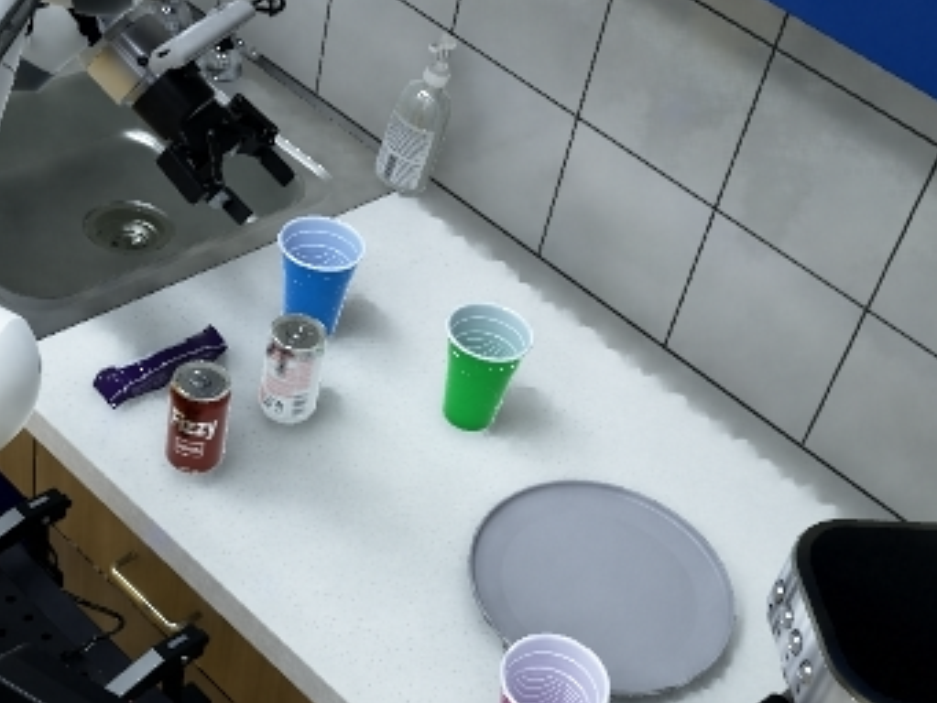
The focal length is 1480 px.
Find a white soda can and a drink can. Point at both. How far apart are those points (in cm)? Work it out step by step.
White soda can: pixel (284, 344), depth ≈ 143.1 cm
Drink can: pixel (190, 396), depth ≈ 134.9 cm
Offset across the image ≈ 8.5 cm
Depth offset = 143.1 - 134.9 = 8.2 cm
Distance = √(offset across the image² + depth offset²) = √(8.5² + 8.2²) = 11.8 cm
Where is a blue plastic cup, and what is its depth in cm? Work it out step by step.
Position in the image: (328, 243)
Opposite edges: (283, 258), (348, 284)
Size in pixels = √((348 - 283)² + (284 - 258)²) = 70 px
Real size ≈ 7.2 cm
Depth = focal length · real size / size in pixels = 1480 · 7.2 / 70 = 152.2 cm
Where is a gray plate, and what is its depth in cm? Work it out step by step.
Position in the image: (619, 550)
Opposite edges: (478, 525), (727, 640)
Size in pixels = √((727 - 478)² + (640 - 525)²) = 274 px
Real size ≈ 26.3 cm
Depth = focal length · real size / size in pixels = 1480 · 26.3 / 274 = 142.1 cm
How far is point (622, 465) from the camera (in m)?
1.57
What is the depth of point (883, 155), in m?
1.46
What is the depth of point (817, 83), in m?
1.47
